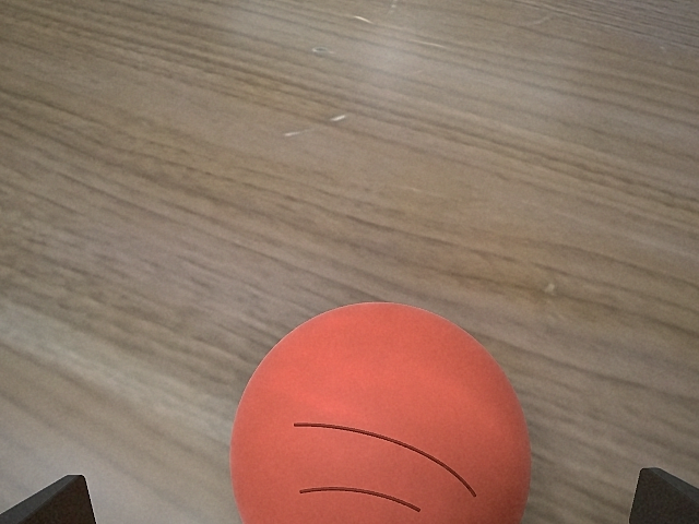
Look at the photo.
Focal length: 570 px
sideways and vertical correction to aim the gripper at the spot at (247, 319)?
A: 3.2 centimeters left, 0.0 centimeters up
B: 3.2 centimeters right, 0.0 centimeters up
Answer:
A
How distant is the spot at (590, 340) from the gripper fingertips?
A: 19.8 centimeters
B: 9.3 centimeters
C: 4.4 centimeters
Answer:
B
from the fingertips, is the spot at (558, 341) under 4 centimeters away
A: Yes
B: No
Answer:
B
